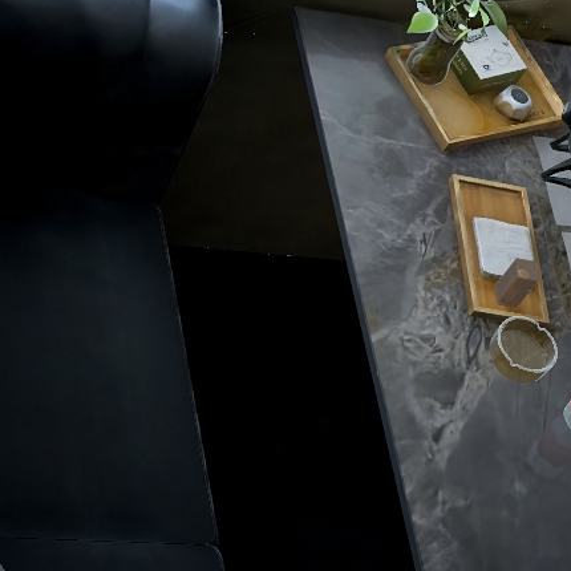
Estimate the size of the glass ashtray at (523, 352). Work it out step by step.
Actual size ≈ 10.4 cm
Edge pixels: (499, 327), (544, 373)
Apparent size = √((544 - 499)² + (373 - 327)²) = 64 px
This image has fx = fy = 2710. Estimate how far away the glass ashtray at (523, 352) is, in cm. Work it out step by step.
Depth = focal length · actual size / apparent size = 2710 · 10.4 / 64 = 440.4 cm
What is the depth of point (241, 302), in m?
5.159
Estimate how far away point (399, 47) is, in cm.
466.8
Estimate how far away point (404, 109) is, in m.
4.618
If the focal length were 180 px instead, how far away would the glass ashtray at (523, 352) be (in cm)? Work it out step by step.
Depth = focal length · actual size / apparent size = 180 · 10.4 / 64 = 29.2 cm
